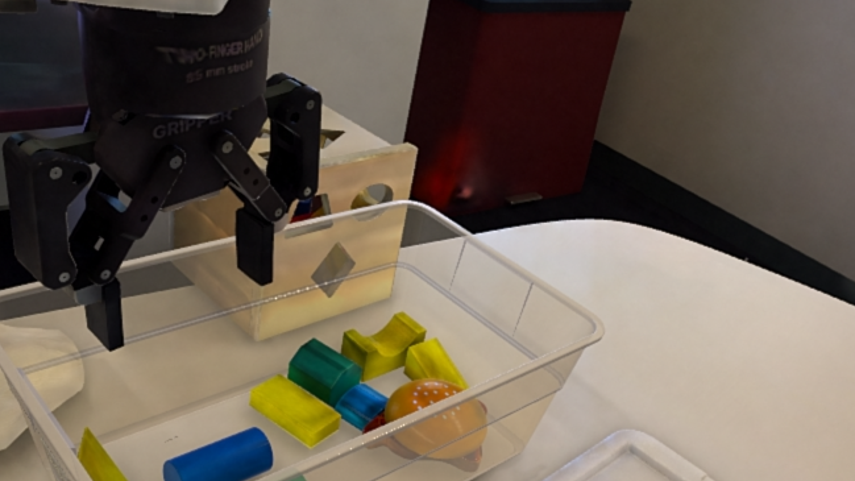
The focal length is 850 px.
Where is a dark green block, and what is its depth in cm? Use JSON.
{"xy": [316, 363], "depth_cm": 59.3}
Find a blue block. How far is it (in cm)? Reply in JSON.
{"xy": [362, 409], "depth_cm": 58.7}
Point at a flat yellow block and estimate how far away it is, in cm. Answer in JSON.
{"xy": [283, 405], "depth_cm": 57.5}
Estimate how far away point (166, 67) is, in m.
0.315
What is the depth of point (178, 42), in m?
0.311
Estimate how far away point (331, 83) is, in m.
1.972
